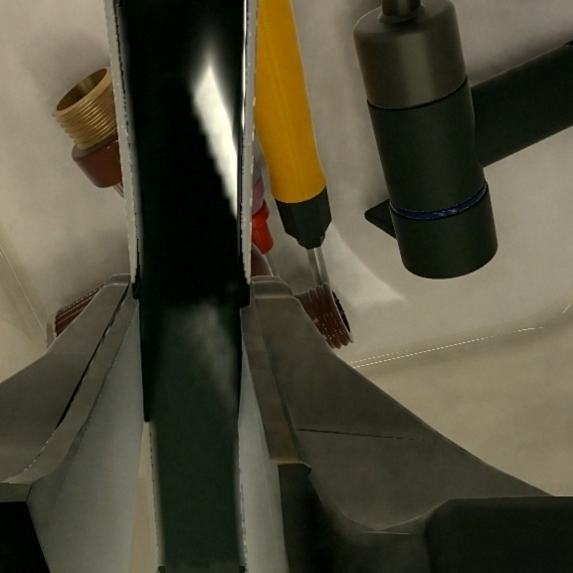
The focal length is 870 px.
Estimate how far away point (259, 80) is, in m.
0.218
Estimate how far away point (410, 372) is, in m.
0.294
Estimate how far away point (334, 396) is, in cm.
9.2
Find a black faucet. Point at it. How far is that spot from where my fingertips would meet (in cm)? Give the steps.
Where the fingertips would meet: pixel (194, 254), depth: about 13.8 cm
Black faucet: pixel (397, 37), depth: about 19.1 cm
Ahead = object depth - fingertip depth = 19.1 - 13.8 = 5.3 cm
Right of the fingertips: about 4.5 cm
Down from the fingertips: about -5.0 cm
Distance = sqrt(ahead^2 + right^2 + down^2) = sqrt(5.3^2 + 4.5^2 + (-5.0)^2) = 8.6 cm
